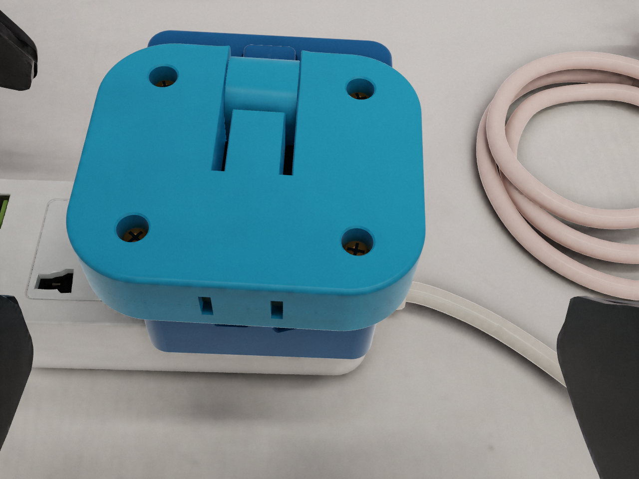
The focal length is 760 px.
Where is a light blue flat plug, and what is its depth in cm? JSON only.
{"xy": [288, 216], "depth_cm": 13.7}
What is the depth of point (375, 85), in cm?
15.4
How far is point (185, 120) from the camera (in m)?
0.147
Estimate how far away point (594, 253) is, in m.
0.252
